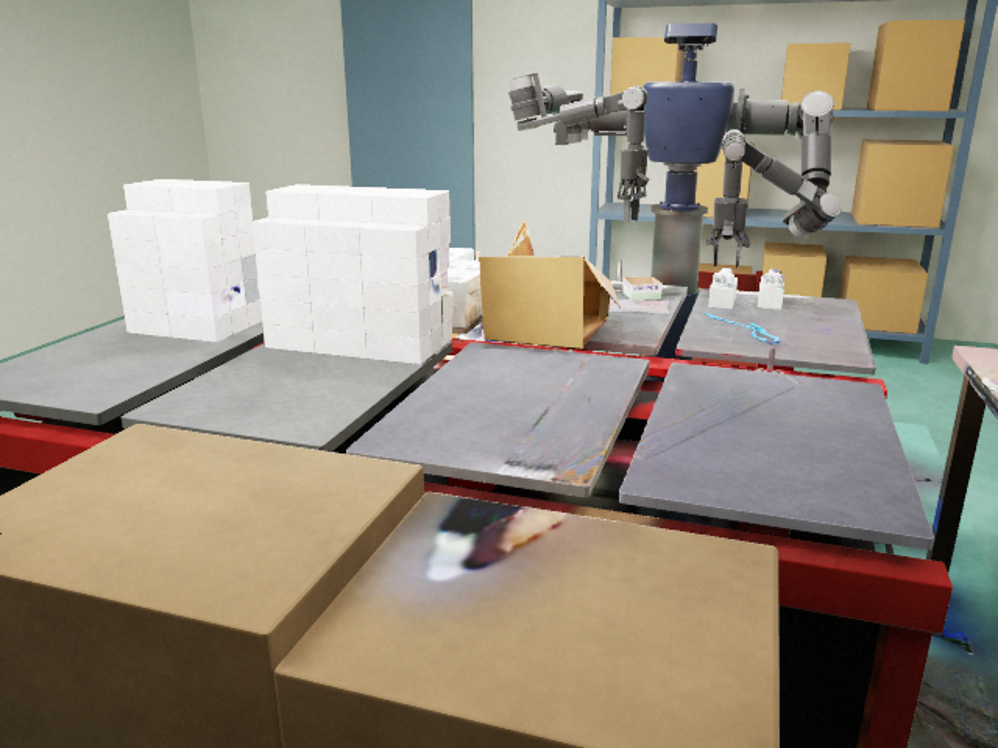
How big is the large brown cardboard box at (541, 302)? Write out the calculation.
Physical size ≈ 36.1 cm
Opposite edges: (481, 303), (618, 301)
Size in the image = sqrt((618 - 481)^2 + (303 - 301)^2) = 137 px
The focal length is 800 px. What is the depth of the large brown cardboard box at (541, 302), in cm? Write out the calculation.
Depth = focal length * physical size / size in the image = 800 * 36.1 / 137 = 210.8 cm
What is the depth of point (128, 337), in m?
2.056
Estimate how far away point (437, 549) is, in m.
1.138
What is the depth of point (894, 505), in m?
1.237
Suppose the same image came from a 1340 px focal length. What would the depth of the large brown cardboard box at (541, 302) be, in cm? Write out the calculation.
Depth = focal length * physical size / size in the image = 1340 * 36.1 / 137 = 353.1 cm
